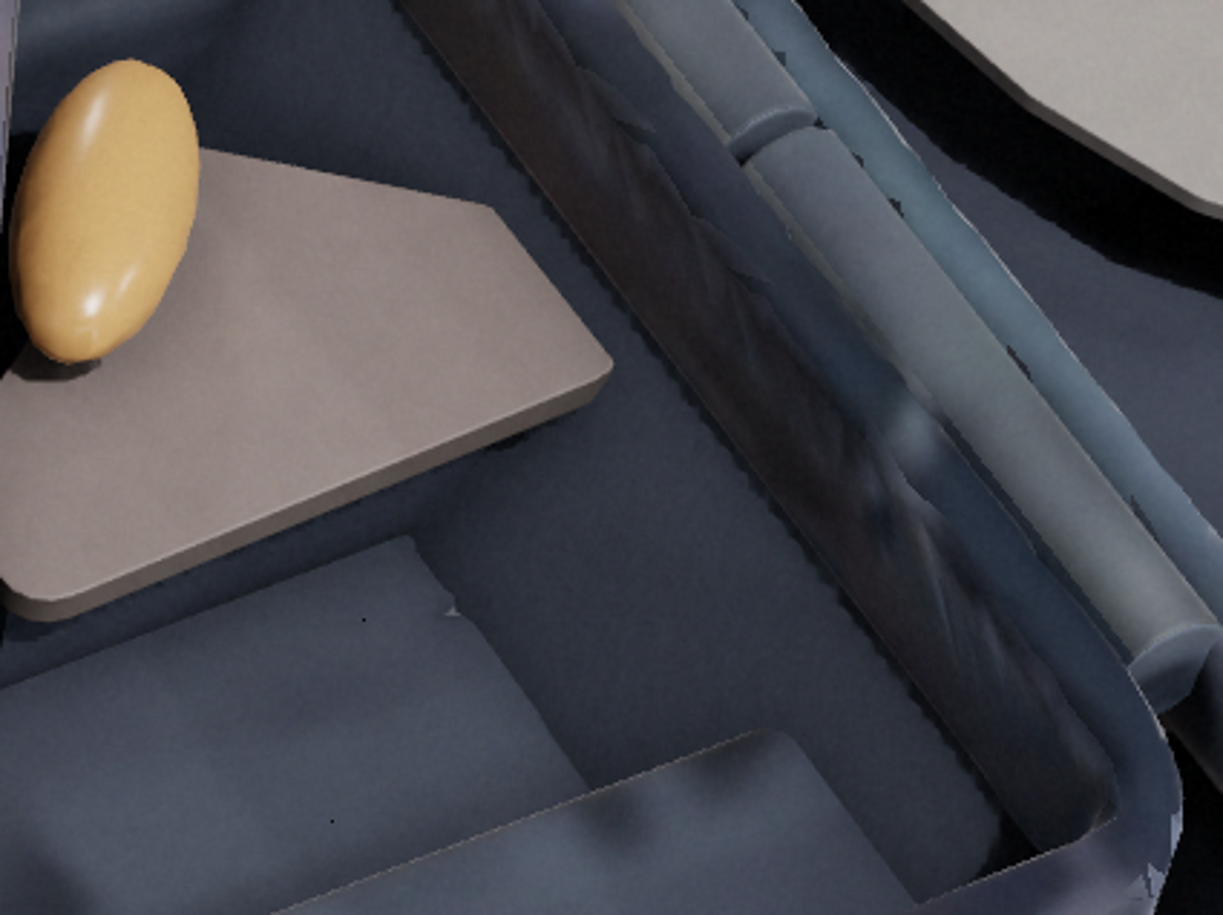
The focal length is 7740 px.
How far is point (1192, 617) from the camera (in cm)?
56.7
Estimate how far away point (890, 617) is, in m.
0.583
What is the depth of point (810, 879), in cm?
58.2
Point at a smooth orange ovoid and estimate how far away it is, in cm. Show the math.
Location: (87, 174)
Edge pixels: (17, 184), (186, 240)
Apparent size = sqrt((186 - 17)^2 + (240 - 184)^2) = 178 px
Physical size ≈ 1.4 cm
Distance = focal length * physical size / apparent size = 7740 * 1.4 / 178 = 60.9 cm
